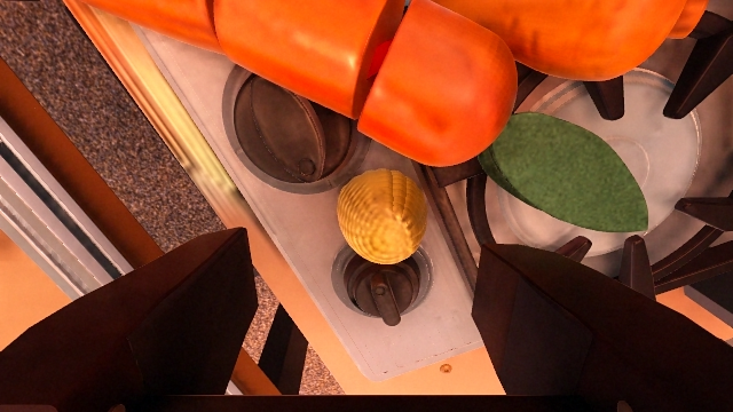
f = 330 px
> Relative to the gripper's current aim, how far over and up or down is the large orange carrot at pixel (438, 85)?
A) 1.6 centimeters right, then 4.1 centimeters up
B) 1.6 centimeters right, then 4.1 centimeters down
A
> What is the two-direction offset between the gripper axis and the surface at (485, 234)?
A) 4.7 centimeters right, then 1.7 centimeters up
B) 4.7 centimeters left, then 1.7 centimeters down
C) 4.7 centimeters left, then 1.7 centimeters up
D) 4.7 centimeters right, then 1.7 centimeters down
D
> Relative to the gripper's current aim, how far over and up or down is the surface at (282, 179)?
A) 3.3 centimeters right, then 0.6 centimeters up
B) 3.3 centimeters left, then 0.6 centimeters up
B
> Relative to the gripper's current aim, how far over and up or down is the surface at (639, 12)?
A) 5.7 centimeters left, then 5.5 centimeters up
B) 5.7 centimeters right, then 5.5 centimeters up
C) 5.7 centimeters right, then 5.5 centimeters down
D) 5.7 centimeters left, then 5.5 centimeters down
B
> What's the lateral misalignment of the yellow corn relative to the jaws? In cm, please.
0.6 centimeters right.
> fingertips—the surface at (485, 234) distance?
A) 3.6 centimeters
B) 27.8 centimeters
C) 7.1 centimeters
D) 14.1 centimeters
C
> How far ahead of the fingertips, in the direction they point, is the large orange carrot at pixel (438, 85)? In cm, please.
1.2 centimeters.
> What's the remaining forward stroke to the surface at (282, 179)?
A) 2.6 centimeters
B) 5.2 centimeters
B
